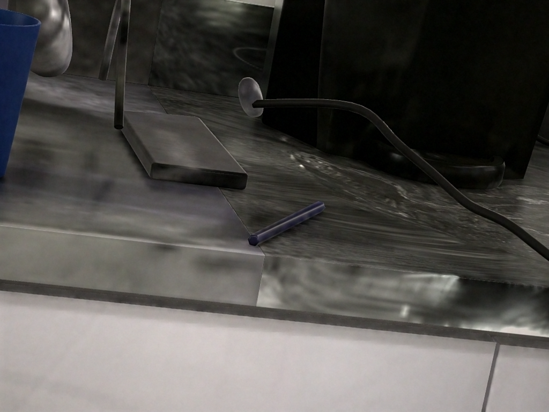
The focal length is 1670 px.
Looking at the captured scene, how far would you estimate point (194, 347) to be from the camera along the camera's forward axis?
3.921 feet

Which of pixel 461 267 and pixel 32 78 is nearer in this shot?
pixel 461 267

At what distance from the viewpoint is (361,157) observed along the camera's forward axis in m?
1.558

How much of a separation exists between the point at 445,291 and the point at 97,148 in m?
0.357

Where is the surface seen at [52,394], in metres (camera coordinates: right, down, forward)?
(-0.157, 0.133, 1.182)

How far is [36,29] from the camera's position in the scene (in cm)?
122.7

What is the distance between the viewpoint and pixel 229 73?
1.760m

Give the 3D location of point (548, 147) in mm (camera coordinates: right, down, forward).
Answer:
(297, -63, 1811)

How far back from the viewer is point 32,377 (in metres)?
1.176

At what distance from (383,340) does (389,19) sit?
0.394 m

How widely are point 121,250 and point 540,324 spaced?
31.9 centimetres

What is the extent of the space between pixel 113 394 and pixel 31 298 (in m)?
0.094

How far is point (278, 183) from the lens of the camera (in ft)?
4.616

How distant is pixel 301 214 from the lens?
1279 millimetres

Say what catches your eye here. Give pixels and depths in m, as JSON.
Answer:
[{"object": "dark rod", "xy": [254, 237], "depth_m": 1.190}, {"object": "power cord", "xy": [439, 180], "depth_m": 1.360}, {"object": "pale oval disc", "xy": [251, 94], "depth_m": 1.524}]

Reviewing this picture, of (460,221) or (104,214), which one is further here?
(460,221)

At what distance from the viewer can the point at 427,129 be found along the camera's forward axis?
1.558m

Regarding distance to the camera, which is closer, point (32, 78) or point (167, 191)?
point (167, 191)
